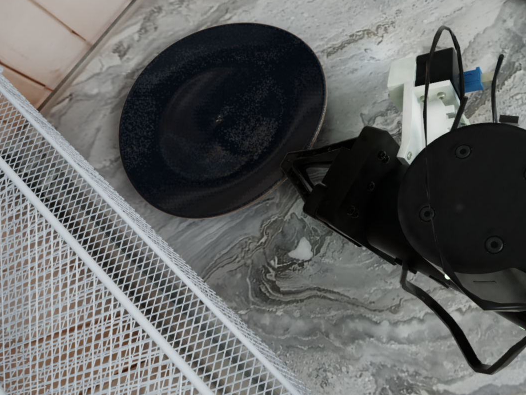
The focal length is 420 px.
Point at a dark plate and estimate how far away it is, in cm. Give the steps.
Position in the image: (241, 85)
Opposite edges: (128, 180), (316, 55)
Apparent span = sqrt((316 - 128)**2 + (180 - 55)**2) = 226 px
Real span ~ 20.1 cm
Depth = focal length * real span / apparent span = 420 * 20.1 / 226 = 37.4 cm
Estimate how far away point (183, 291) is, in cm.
38.0
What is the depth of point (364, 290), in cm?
35.4
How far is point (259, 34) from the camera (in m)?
0.369
